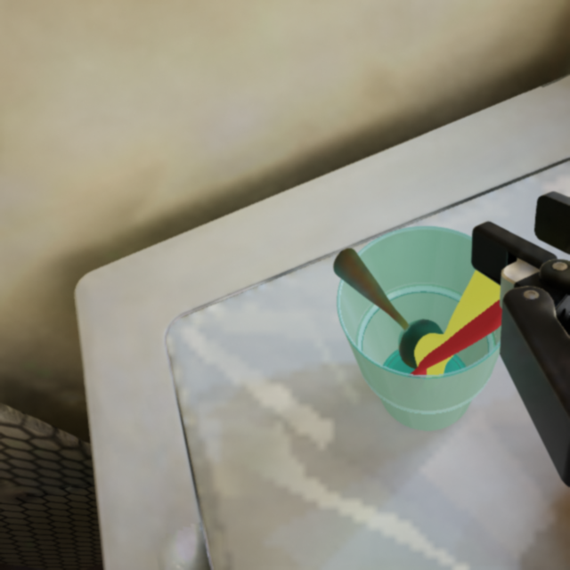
> I want to know how far the grey spoon near column 361, row 279 is from pixel column 188, row 23. A rough figure will do.
around 0.26 m
> Which one's nearer, the grey spoon near column 361, row 279 or pixel column 442, row 506?
the grey spoon near column 361, row 279
> What's the as-the-crow-flies distance from pixel column 442, row 506 to pixel column 504, row 383? A rough figure will do.
around 0.09 m
> closer one? pixel column 382, row 66 / pixel column 51, row 525
pixel column 382, row 66
> closer to camera: pixel column 137, row 350 or pixel column 504, row 383?
pixel column 504, row 383
> How far away does pixel column 188, row 23 sit from the point where this was shot? A rough figure will do.
around 0.40 m
> In this image, is pixel column 400, row 16 over 1.1 m away from the camera? Yes or no?
no
> Kindly provide the distance between pixel column 51, row 525 and pixel column 382, row 66. A rough figure will do.
around 0.95 m
